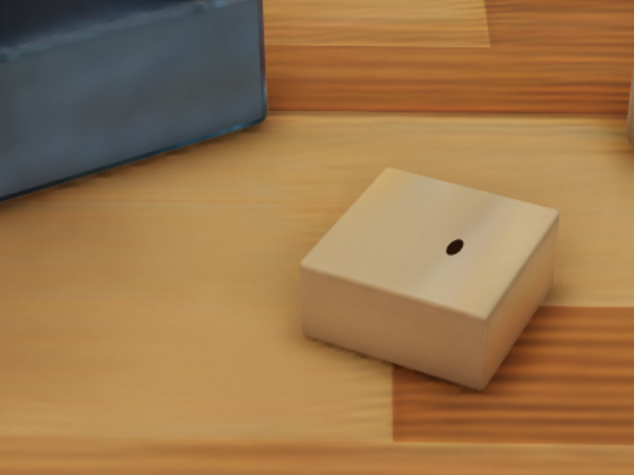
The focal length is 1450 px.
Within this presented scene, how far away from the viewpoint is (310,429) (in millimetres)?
200

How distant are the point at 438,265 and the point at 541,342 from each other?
0.021 m

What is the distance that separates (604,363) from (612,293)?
18 millimetres

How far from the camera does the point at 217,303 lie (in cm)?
22.4

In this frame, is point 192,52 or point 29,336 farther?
point 192,52

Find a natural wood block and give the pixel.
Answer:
[452,318]

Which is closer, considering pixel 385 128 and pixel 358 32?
pixel 385 128

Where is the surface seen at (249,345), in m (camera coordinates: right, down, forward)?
(-0.010, 0.016, 0.216)

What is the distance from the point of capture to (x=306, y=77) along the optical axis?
28.6cm

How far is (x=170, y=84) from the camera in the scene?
25.3cm

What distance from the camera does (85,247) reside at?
0.778 ft

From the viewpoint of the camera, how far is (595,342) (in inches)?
8.46

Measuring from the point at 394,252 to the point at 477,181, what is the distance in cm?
4.7

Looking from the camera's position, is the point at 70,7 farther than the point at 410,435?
Yes

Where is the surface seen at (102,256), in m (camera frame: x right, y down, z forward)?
(-0.035, 0.003, 0.235)

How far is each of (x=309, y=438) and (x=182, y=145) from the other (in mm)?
80

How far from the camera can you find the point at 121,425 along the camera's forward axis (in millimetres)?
201

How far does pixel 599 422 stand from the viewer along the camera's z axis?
0.656 ft
